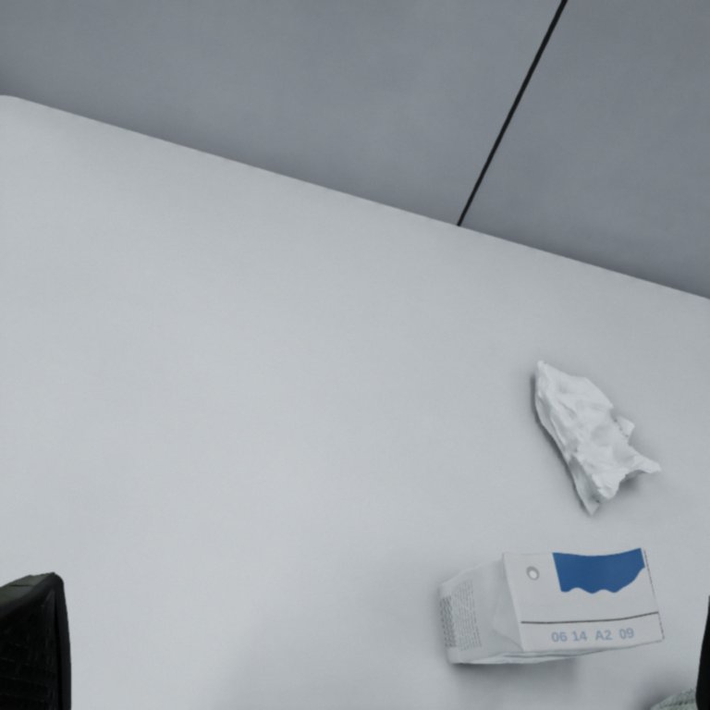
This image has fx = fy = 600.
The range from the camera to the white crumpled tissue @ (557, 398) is 37.9cm.
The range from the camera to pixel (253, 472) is 35.8cm.
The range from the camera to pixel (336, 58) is 37.3cm.
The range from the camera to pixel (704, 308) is 46.5cm.
